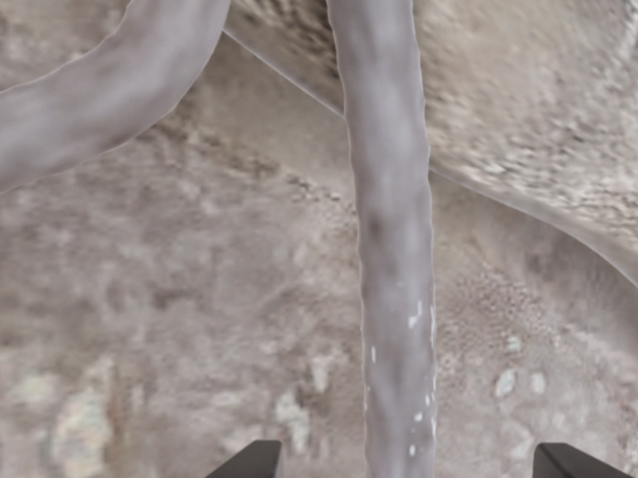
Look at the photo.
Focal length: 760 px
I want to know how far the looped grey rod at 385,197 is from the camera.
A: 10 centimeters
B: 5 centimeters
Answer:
A
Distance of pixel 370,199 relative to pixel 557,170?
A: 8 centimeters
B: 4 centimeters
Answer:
B
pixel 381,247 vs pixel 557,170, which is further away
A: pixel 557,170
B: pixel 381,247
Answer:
A
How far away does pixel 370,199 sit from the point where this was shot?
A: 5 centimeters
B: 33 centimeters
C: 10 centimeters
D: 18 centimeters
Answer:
C
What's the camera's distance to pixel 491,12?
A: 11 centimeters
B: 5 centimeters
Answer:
A
